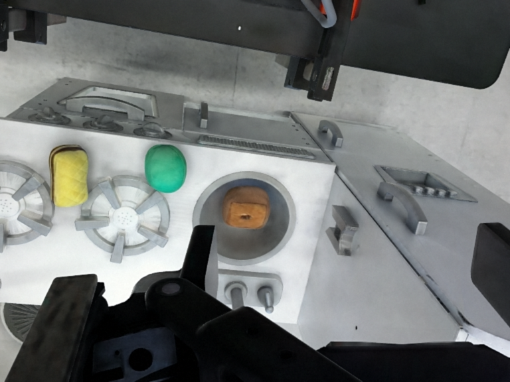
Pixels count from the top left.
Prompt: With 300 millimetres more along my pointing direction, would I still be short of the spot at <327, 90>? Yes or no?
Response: No.

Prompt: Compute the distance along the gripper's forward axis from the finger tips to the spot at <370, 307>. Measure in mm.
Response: About 334 millimetres along the axis.

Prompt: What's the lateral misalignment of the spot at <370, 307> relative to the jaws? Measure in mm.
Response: Close to 107 millimetres to the right.

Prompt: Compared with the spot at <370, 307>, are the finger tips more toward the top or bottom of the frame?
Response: The finger tips are nearer the top of the frame than the spot at <370, 307>.

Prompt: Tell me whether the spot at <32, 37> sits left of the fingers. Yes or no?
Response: Yes.

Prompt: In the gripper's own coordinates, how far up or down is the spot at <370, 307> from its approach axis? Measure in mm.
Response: The gripper should go 254 millimetres down.

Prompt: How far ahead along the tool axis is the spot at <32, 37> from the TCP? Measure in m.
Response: The spot at <32, 37>: 0.302 metres.

